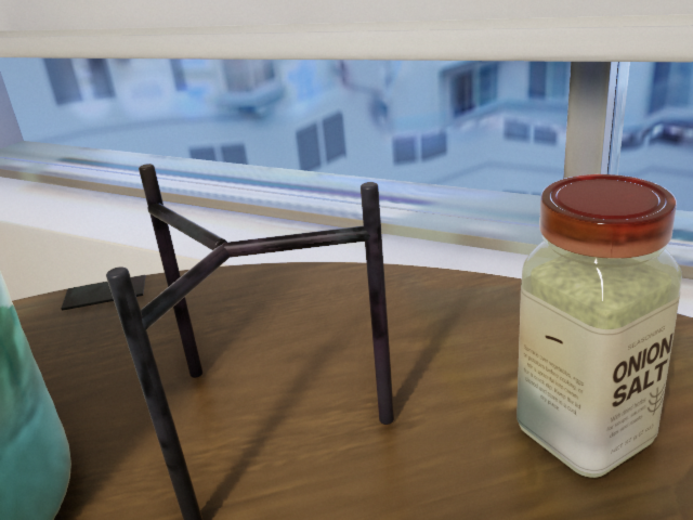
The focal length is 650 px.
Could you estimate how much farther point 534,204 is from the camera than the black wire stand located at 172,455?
68.0 centimeters

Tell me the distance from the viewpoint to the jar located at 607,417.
23.4 centimeters

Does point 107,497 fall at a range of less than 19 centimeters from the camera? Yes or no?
no

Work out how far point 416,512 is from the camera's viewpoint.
24.5 centimeters

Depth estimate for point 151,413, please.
21.8 centimeters

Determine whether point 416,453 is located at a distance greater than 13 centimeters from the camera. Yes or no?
yes

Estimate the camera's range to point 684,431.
26.9 centimeters

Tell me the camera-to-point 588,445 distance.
24.1 centimeters

